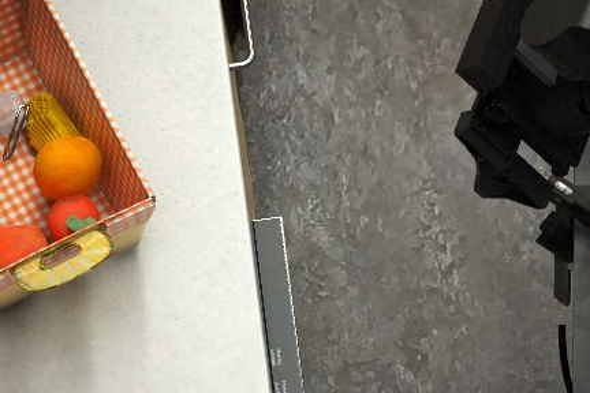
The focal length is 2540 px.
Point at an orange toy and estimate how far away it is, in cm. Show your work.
Position in the image: (73, 168)
Endpoints: (33, 173), (102, 160)
Apparent span = sqrt((102 - 33)^2 + (173 - 160)^2) = 70 px
Real span: about 5.9 cm
Depth = focal length * real span / apparent span = 2540 * 5.9 / 70 = 214.1 cm
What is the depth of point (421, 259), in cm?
312.4
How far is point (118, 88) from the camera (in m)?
2.238
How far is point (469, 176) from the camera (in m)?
3.169
